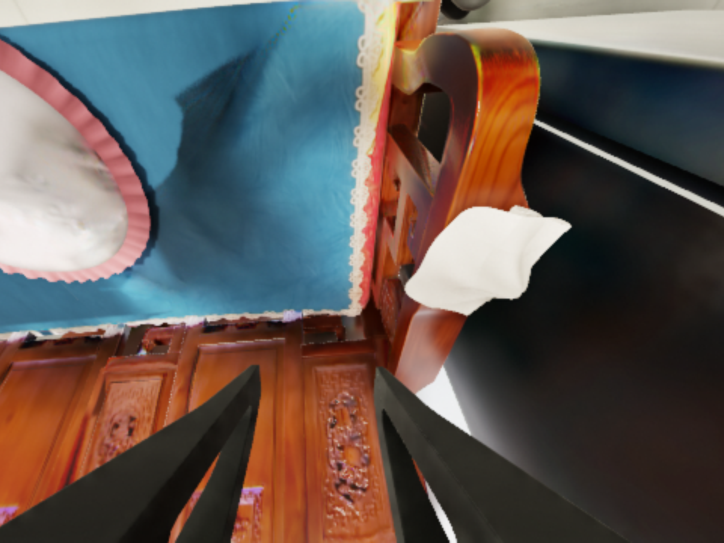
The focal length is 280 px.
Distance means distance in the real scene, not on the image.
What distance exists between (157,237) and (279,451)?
18.81 inches

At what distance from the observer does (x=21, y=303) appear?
521 millimetres

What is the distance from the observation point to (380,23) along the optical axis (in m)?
0.342

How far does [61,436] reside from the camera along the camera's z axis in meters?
0.481

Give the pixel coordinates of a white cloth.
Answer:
(457, 261)

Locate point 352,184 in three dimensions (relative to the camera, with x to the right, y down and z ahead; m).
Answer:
(-0.028, -0.148, 0.480)

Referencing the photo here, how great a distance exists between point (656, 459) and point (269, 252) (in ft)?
1.848

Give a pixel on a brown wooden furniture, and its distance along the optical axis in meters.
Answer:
(490, 147), 0.224 meters

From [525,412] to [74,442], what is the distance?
83.7cm

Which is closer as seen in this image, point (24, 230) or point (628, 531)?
point (628, 531)

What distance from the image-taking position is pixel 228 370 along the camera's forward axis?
0.587 m

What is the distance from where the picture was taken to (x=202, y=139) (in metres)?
0.383

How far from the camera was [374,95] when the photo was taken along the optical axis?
392 millimetres

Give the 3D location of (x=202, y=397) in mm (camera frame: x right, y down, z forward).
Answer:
(-352, 272, 550)

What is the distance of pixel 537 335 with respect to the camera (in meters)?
0.431

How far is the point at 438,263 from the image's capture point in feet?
0.917

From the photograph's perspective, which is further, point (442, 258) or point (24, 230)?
point (24, 230)

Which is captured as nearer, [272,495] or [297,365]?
[272,495]

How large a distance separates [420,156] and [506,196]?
0.487 feet
